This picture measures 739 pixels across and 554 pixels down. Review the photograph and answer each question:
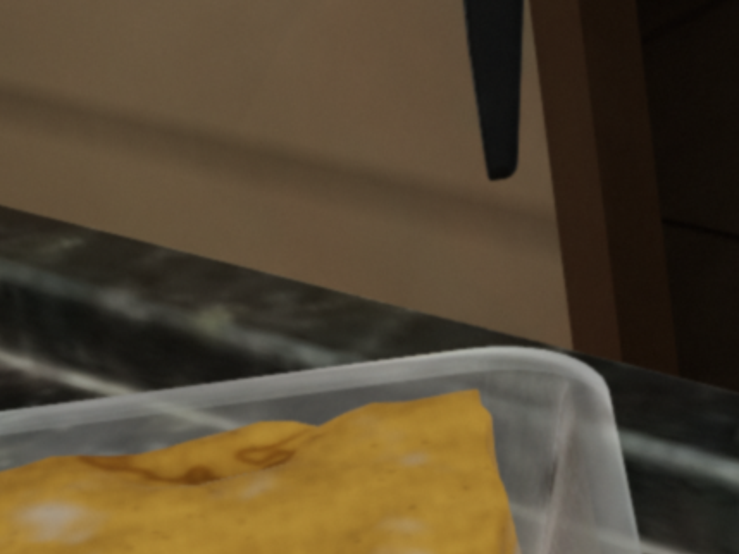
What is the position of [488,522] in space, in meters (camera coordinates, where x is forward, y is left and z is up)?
(0.551, -0.015, -0.031)

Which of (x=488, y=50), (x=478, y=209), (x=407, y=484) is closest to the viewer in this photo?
(x=488, y=50)

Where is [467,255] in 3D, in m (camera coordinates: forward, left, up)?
(2.194, -0.049, 0.011)

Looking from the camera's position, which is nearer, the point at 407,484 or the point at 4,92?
the point at 407,484

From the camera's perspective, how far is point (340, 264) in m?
2.267

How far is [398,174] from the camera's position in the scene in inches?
86.92

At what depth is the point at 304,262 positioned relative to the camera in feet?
7.502

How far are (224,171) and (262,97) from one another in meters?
0.062

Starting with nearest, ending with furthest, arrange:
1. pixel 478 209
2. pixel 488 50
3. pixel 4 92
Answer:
pixel 488 50
pixel 478 209
pixel 4 92

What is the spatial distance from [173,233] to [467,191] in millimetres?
237

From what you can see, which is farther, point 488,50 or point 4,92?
point 4,92

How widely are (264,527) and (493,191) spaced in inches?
63.27

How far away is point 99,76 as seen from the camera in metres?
2.347

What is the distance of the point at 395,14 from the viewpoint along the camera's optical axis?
2.164m

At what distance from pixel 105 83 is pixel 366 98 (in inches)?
7.87

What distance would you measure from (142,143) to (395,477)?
5.858 feet

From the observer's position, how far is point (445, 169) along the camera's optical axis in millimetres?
2182

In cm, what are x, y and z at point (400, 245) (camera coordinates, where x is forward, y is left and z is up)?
(222.7, -1.6, 1.6)

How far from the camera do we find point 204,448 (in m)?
0.585

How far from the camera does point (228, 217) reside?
231.6 centimetres

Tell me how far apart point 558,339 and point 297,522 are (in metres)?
1.616

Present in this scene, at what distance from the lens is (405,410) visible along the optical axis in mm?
584

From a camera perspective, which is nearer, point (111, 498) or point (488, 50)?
point (488, 50)
